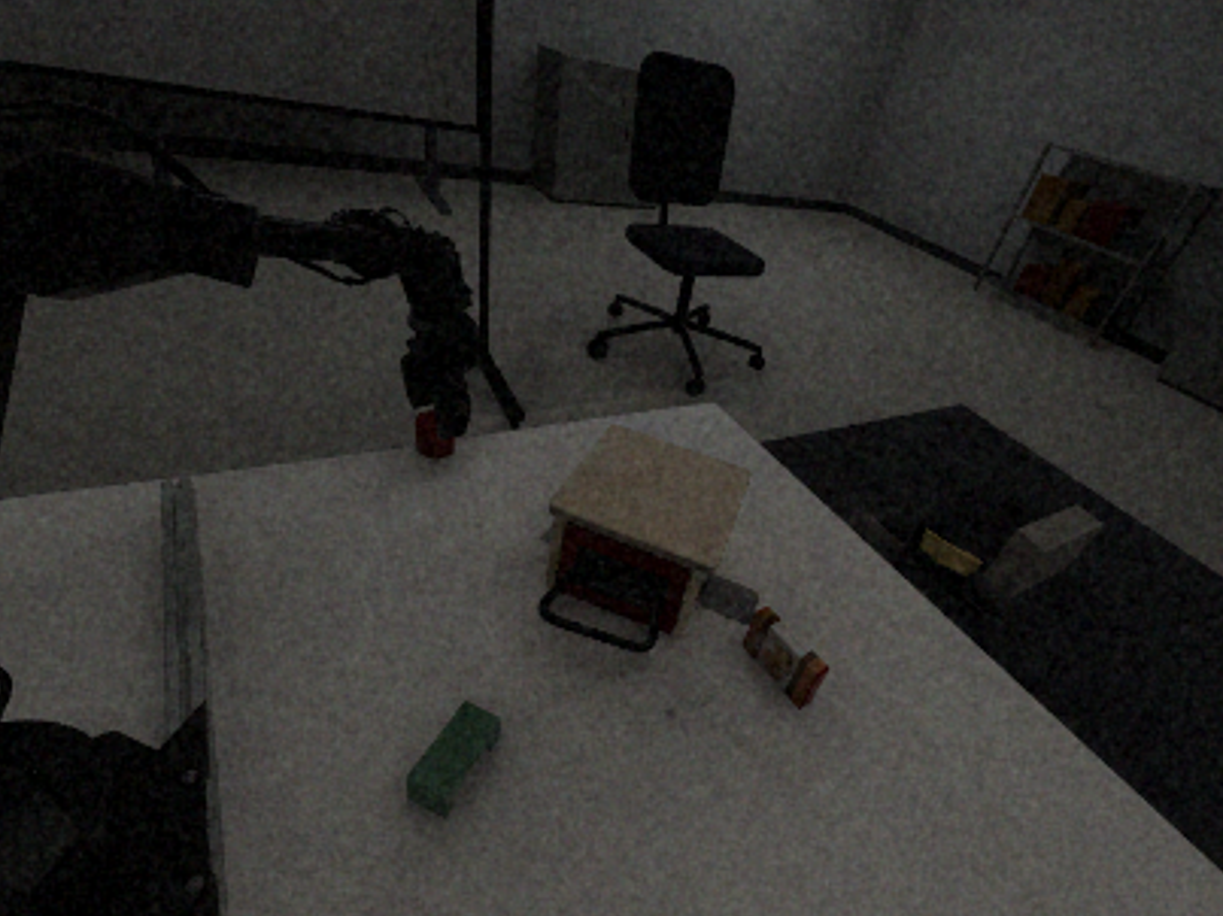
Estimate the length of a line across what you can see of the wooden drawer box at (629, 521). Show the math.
Actual span ≈ 15.2 cm
Edges: (553, 494), (721, 555)
Span in the image = √((721 - 553)² + (555 - 494)²) = 179 px
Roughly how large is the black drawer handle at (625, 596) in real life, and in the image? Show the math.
Actual span ≈ 11.4 cm
Edges: (558, 572), (676, 615)
Span in the image = √((676 - 558)² + (615 - 572)²) = 126 px
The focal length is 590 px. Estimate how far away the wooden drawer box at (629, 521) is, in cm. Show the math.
Depth = focal length · actual span / span in the image = 590 · 15.2 / 179 = 50.1 cm
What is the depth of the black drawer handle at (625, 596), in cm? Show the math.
Depth = focal length · actual span / span in the image = 590 · 11.4 / 126 = 53.4 cm
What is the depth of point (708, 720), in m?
0.48
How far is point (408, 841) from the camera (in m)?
0.37
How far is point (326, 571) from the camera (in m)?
0.51
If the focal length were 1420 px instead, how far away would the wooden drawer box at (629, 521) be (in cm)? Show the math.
Depth = focal length · actual span / span in the image = 1420 · 15.2 / 179 = 120.6 cm
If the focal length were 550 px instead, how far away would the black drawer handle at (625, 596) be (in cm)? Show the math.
Depth = focal length · actual span / span in the image = 550 · 11.4 / 126 = 49.8 cm
